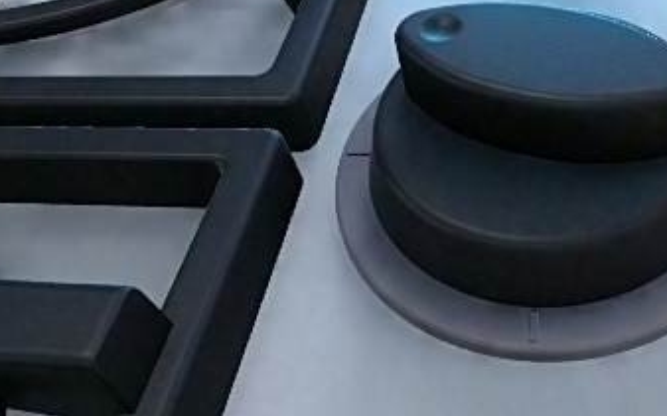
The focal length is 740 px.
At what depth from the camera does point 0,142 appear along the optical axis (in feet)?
0.379

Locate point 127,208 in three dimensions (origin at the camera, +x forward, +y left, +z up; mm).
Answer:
(116, 29, 1)

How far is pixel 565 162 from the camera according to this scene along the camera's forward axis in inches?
3.37

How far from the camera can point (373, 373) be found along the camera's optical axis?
0.293 feet

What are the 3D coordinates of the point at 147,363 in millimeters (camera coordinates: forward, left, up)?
(84, 18, -15)

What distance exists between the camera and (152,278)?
10.6 cm

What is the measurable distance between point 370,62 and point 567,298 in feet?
0.190

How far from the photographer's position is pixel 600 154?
8.3cm

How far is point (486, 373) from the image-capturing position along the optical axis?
85mm

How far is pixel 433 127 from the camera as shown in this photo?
0.310 feet

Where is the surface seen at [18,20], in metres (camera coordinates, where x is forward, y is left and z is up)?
(0.129, 0.050, 0.031)

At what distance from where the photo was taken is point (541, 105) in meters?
0.080

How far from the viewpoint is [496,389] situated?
84 millimetres
